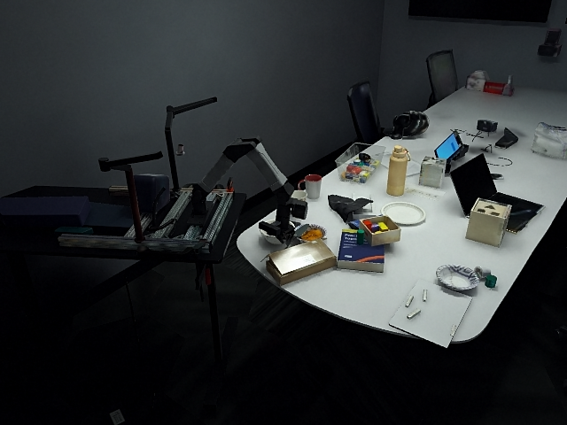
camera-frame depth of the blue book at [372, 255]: 1.9 m
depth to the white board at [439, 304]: 1.6 m
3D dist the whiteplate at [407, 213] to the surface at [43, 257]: 1.9 m
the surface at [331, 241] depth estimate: 2.0 m
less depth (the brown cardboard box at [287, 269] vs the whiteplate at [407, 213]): the brown cardboard box
